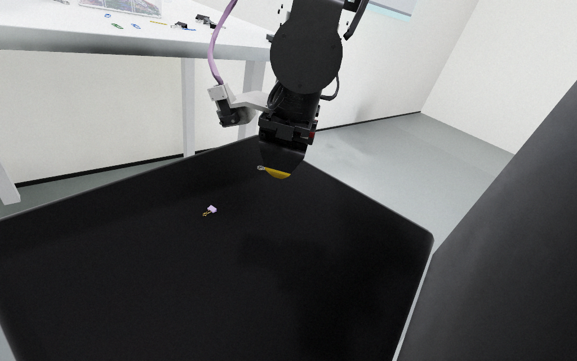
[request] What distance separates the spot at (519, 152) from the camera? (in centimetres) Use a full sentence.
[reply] Along the camera's viewing axis, the spot at (519, 152) is 37.6 cm out.
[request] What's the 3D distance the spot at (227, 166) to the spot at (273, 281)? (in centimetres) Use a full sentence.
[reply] The distance separating the spot at (227, 166) and the spot at (273, 281) is roughly 32.4 cm.
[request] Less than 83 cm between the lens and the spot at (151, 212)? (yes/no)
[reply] Yes
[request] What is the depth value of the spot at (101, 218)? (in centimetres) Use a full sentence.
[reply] Along the camera's viewing axis, the spot at (101, 218) is 42.7 cm out.
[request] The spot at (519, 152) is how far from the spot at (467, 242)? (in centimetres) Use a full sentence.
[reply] As the crow flies, the spot at (467, 242) to the spot at (519, 152) is 15.8 cm.
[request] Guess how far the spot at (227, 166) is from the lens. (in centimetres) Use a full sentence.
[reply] The scene depth at the spot at (227, 166) is 62.5 cm.
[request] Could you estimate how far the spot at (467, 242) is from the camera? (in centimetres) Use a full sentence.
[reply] As far as I can tell, the spot at (467, 242) is 35.7 cm from the camera.
